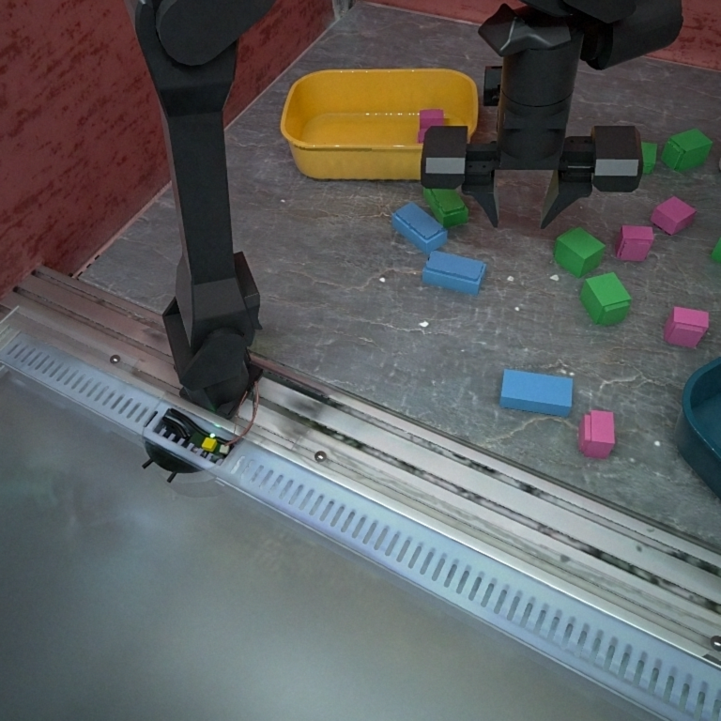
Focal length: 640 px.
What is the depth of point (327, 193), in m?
0.81
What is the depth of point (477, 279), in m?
0.69
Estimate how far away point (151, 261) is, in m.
0.77
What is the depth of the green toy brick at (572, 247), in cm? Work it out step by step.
Actual size ≈ 5.5 cm
Opposite edges: (558, 236), (597, 266)
Size in the image = √((597 − 558)² + (266 − 236)²) = 49 px
Depth = focal length × actual size / size in the image = 640 × 5.5 / 49 = 71.8 cm
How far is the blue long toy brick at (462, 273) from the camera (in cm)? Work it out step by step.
Actual size ≈ 6.5 cm
Opposite edges: (425, 265), (483, 279)
Size in the image = √((483 − 425)² + (279 − 265)²) = 60 px
Depth = focal length × actual size / size in the image = 640 × 6.5 / 60 = 69.3 cm
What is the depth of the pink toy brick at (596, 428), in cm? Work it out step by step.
Actual size ≈ 4.4 cm
Opposite edges: (596, 410), (596, 457)
Size in the image = 457 − 410 = 47 px
Depth = focal length × actual size / size in the image = 640 × 4.4 / 47 = 59.9 cm
